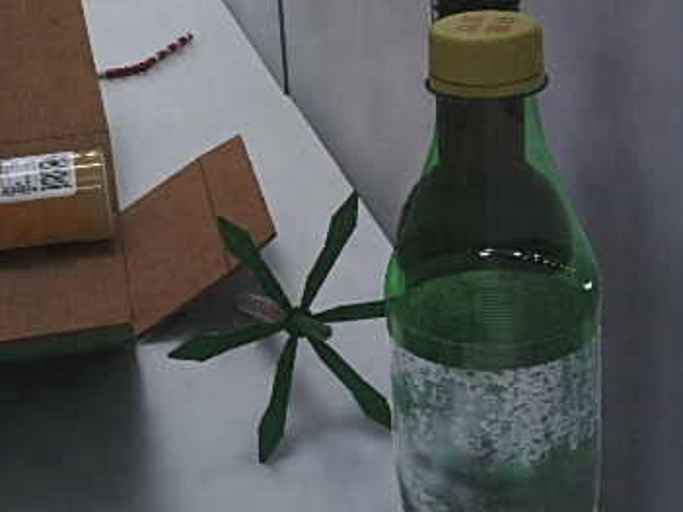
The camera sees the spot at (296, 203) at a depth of 90.2 cm.
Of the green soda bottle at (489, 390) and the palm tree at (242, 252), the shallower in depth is the green soda bottle.
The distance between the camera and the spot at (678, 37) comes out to 44.1 cm.
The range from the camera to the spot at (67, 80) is 96.3 cm.
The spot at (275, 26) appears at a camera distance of 109.1 cm.
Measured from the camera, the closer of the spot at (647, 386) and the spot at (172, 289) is the spot at (647, 386).
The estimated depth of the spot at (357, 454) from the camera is 64.0 cm.
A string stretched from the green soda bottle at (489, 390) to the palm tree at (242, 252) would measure 25.8 cm.
